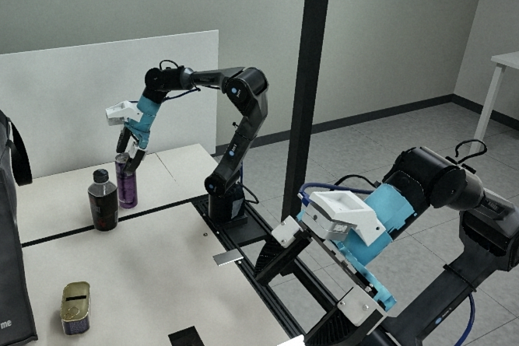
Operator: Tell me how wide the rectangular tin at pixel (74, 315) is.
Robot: 60 mm
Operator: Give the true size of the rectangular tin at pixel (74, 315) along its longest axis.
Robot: 108 mm
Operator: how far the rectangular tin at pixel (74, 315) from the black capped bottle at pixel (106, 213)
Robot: 305 mm
